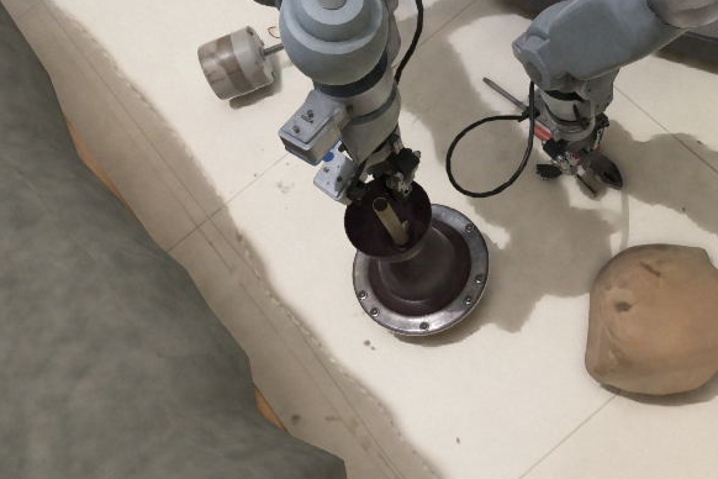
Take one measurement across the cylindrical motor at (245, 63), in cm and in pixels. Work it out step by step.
Real size ≈ 9.6 cm
Edge pixels: (232, 31), (255, 89)
Size in pixels = √((255 - 232)² + (89 - 31)²) = 62 px
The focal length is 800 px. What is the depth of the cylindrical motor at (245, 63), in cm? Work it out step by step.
Distance = focal length · real size / size in pixels = 800 · 9.6 / 62 = 123.9 cm
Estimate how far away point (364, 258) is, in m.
1.147
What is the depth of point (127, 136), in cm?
137.4
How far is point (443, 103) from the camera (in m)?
1.268
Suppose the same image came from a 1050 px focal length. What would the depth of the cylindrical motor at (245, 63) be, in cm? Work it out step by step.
Distance = focal length · real size / size in pixels = 1050 · 9.6 / 62 = 162.6 cm
